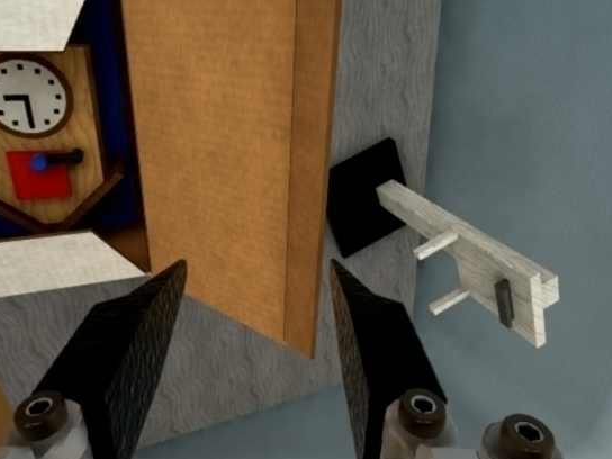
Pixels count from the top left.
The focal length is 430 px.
The distance of the surface at (x=304, y=62) from the clock stand at (x=380, y=195) is about 33 centimeters.
Looking through the camera, the surface at (x=304, y=62) is about 16 centimeters away.
The camera sees the clock stand at (x=380, y=195) at a depth of 48 centimeters.
Depth comparison of the surface at (x=215, y=288) and the surface at (x=92, y=321): the farther is the surface at (x=215, y=288).
Looking at the surface at (x=272, y=277) and the surface at (x=322, y=35), the one further back is the surface at (x=272, y=277).
The camera is separated from the surface at (x=542, y=19) by 46 centimeters.
